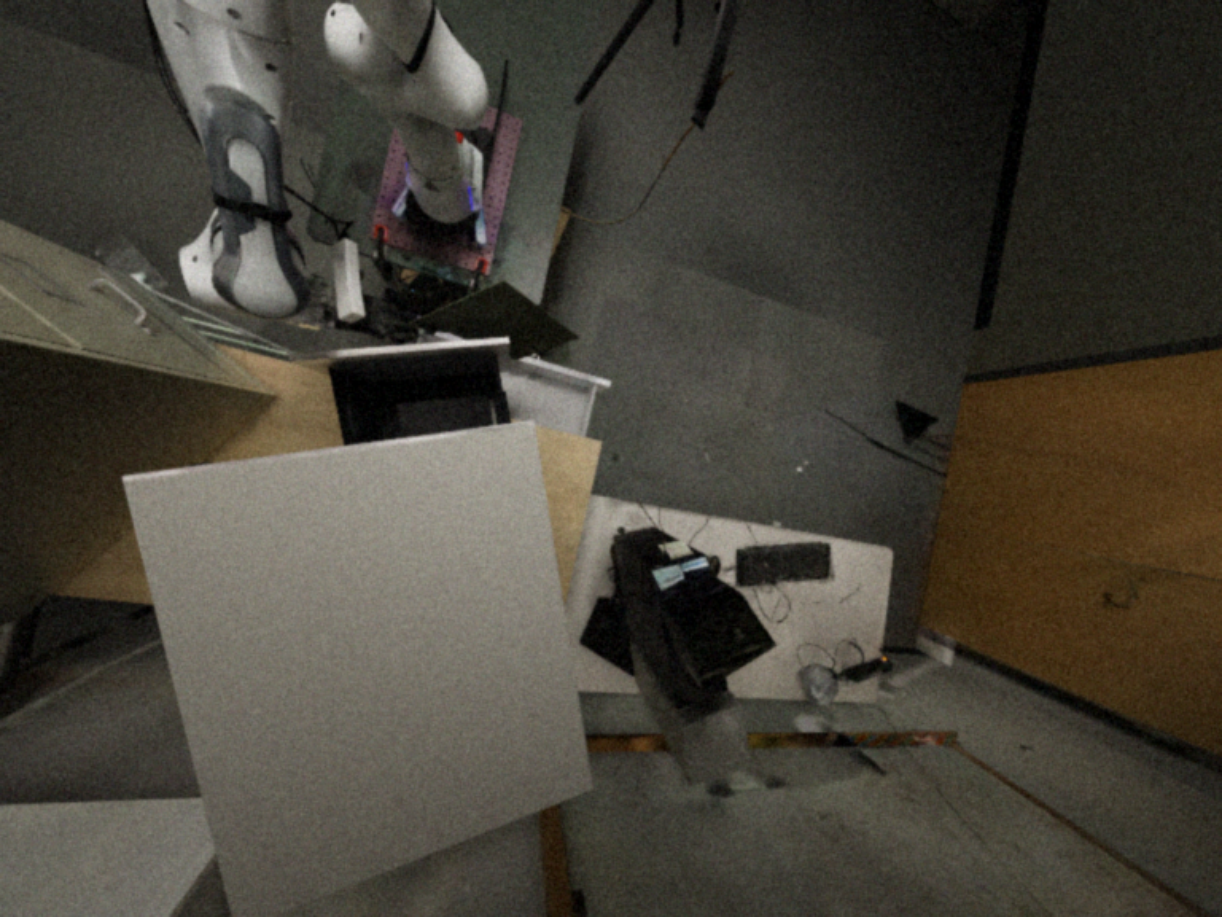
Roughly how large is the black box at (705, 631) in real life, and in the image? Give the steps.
Actual span ≈ 22.2 cm
Edges: (676, 650), (749, 605)
Span in pixels = √((749 - 676)² + (650 - 605)²) = 86 px
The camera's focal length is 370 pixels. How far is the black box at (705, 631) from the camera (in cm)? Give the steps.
Distance = focal length × actual span / span in pixels = 370 × 22.2 / 86 = 95.5 cm
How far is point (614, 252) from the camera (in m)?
2.051
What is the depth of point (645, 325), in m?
2.111
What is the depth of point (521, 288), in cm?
108.3
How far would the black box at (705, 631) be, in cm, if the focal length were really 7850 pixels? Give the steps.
Distance = focal length × actual span / span in pixels = 7850 × 22.2 / 86 = 2026.4 cm
